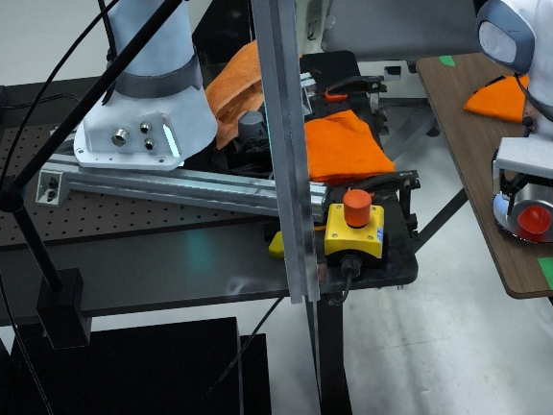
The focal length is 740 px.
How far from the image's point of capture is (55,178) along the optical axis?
3.787 feet

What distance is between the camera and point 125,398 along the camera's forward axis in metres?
1.534

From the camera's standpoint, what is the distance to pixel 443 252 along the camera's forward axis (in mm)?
2056

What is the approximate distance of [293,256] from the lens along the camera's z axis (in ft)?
3.030

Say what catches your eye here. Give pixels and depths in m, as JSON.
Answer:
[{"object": "clamp", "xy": [366, 83], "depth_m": 1.287}, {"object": "red round fruit", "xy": [535, 219], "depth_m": 1.082}, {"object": "yellow emergency stop box", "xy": [358, 235], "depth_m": 0.991}]

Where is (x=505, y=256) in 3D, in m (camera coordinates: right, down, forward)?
(0.337, 0.071, 1.080)

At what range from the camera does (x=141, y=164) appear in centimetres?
110.3

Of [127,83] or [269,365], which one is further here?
[269,365]

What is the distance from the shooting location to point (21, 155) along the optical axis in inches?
49.46

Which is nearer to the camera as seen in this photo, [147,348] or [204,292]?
[204,292]

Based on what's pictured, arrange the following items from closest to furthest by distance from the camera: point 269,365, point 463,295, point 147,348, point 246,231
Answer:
point 246,231 → point 147,348 → point 269,365 → point 463,295

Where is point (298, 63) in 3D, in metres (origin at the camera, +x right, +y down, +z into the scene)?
(0.022, -0.143, 0.735)

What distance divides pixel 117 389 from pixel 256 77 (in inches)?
29.21

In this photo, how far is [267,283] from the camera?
39.99 inches

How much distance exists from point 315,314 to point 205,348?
0.276m

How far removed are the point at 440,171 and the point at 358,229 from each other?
137.8cm

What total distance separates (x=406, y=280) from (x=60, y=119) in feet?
2.340

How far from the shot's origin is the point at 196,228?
1105mm
